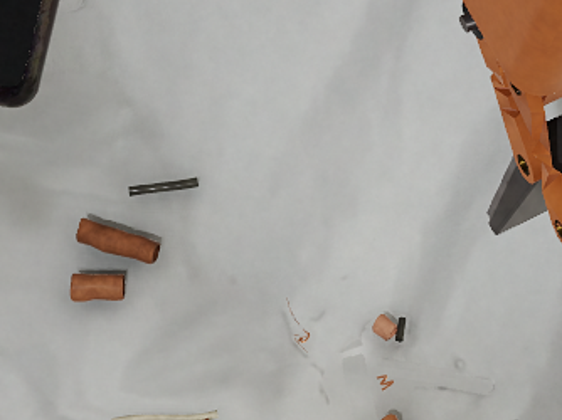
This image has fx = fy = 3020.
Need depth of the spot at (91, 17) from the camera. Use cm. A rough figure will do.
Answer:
104
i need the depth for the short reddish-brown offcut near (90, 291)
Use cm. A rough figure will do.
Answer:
98
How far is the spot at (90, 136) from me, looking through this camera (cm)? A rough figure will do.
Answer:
102
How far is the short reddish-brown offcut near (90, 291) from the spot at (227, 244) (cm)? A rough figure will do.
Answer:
5
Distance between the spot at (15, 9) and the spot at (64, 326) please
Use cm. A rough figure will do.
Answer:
11
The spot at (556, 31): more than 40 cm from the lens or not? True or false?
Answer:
True
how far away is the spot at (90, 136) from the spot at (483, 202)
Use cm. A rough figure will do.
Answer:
14
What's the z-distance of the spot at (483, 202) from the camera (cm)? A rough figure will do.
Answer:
99
